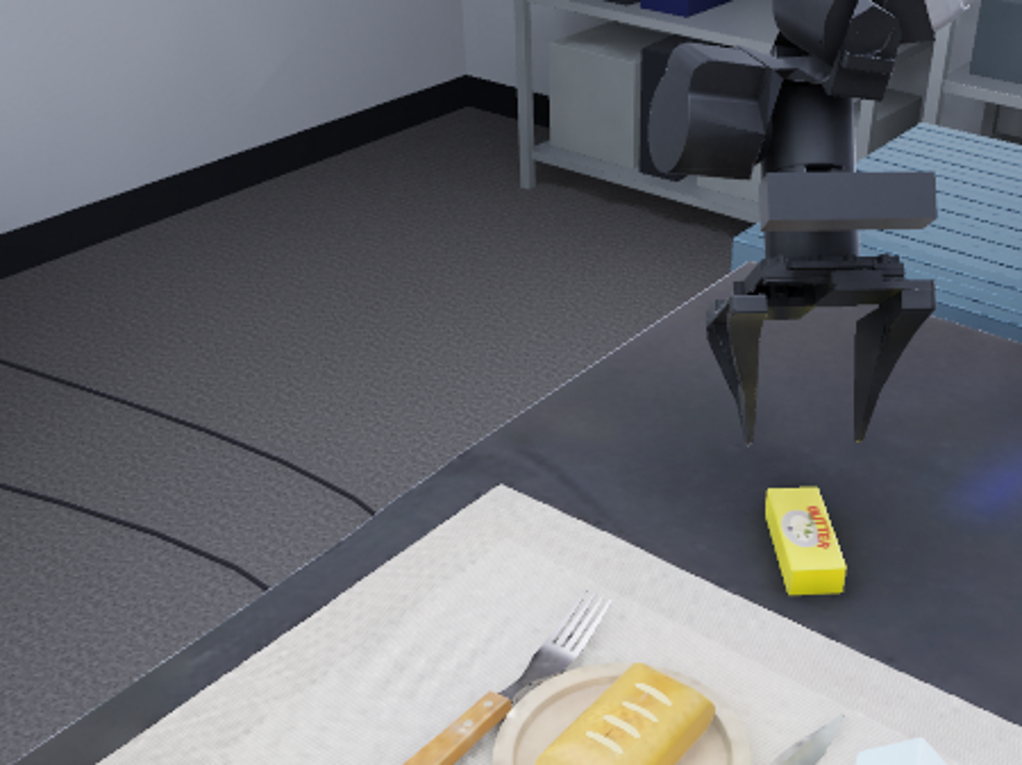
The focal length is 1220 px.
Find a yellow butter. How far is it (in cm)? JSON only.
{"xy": [800, 543], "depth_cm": 75.7}
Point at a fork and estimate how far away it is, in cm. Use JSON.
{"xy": [457, 734], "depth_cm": 62.6}
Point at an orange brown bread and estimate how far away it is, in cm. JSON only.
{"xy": [643, 750], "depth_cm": 59.2}
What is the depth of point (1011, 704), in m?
0.678
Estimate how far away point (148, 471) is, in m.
2.234
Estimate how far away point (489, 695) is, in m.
0.650
